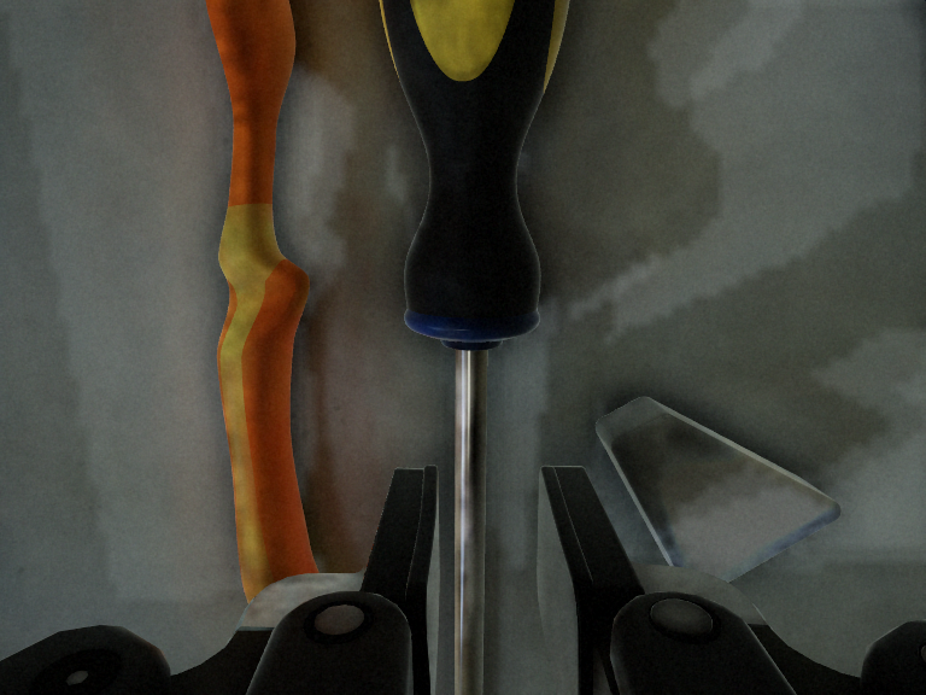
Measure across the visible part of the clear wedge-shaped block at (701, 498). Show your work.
Real size ≈ 2.4 cm
Endpoints: (668, 563), (732, 441)
Size in the image = sqrt((732 - 668)^2 + (563 - 441)^2) = 138 px
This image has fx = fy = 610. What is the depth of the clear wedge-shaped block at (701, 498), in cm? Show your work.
Depth = focal length * real size / size in the image = 610 * 2.4 / 138 = 10.6 cm
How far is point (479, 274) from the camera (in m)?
0.088
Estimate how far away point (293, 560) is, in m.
0.105
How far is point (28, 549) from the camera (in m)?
0.119
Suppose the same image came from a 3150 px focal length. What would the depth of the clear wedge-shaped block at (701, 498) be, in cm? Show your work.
Depth = focal length * real size / size in the image = 3150 * 2.4 / 138 = 54.8 cm
